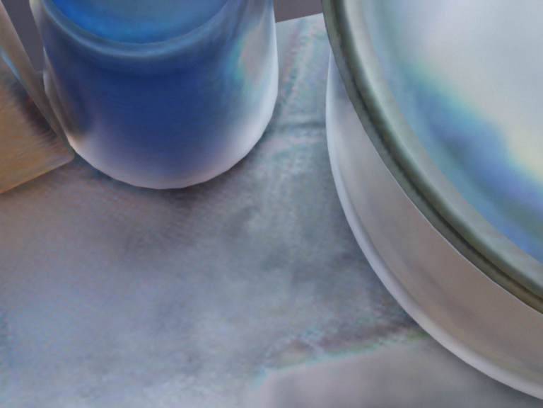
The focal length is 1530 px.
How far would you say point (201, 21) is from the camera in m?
0.532

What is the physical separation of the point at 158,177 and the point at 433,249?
0.153 metres

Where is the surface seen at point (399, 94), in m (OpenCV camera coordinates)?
(0.040, -0.034, 0.477)

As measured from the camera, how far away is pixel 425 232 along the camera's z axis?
1.701 feet

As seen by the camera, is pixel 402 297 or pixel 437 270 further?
pixel 402 297

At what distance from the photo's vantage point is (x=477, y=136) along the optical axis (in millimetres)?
471

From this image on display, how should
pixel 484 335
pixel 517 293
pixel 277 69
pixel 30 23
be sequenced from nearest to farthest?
pixel 517 293
pixel 484 335
pixel 277 69
pixel 30 23

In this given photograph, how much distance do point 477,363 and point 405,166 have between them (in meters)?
0.169

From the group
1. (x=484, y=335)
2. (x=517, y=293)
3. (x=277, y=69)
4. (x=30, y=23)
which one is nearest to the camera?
(x=517, y=293)

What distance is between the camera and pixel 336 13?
48.5 centimetres

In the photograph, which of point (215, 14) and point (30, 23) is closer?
point (215, 14)

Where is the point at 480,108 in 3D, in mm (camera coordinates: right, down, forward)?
(64, -30, 472)

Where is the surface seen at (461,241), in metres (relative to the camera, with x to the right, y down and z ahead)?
(0.058, 0.011, 0.468)

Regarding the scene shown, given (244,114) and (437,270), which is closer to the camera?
(437,270)

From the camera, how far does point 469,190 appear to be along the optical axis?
1.538 ft

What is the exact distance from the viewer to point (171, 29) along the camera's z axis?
1.741 ft

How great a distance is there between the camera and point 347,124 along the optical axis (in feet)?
1.826

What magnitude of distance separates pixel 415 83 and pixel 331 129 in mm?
142

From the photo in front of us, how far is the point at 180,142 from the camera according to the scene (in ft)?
1.972

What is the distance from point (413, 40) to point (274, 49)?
14.7 centimetres

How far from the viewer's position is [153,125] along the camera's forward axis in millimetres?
582

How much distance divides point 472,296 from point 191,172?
153mm

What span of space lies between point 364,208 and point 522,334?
8.7 centimetres
